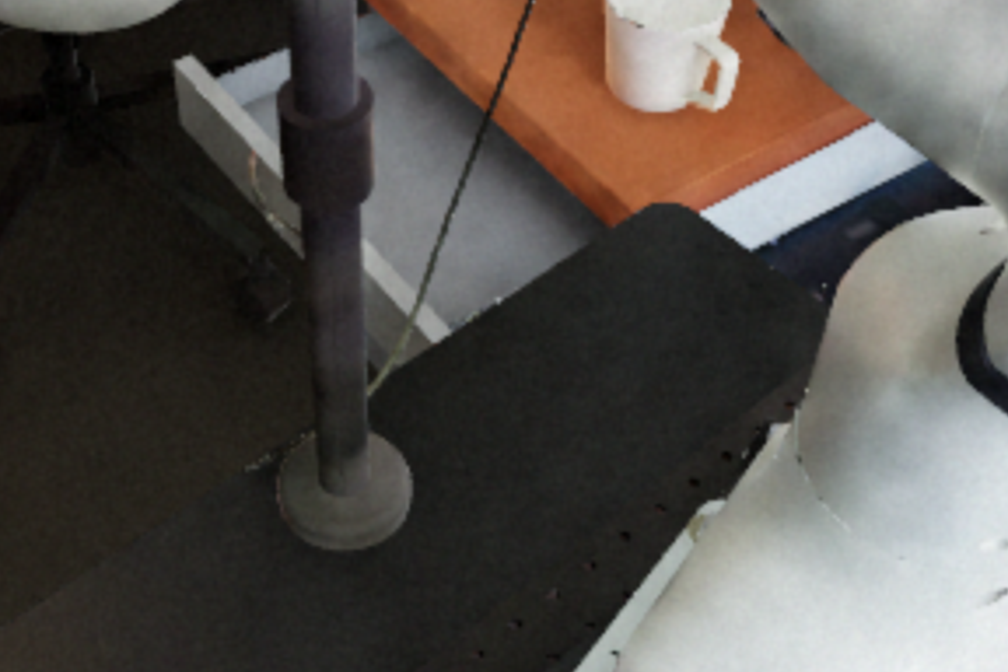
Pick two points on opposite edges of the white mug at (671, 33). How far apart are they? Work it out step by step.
True span ≈ 8.6 cm
Opposite edges: (605, 33), (721, 33)
Apparent span = 721 - 605 = 116 px
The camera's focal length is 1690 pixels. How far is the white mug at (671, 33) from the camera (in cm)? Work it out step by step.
Depth = focal length · true span / apparent span = 1690 · 8.6 / 116 = 125.3 cm
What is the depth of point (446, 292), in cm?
133.0
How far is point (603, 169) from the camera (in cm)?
128.1
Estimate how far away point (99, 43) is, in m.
2.256
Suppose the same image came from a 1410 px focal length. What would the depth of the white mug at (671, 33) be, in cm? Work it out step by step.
Depth = focal length · true span / apparent span = 1410 · 8.6 / 116 = 104.5 cm
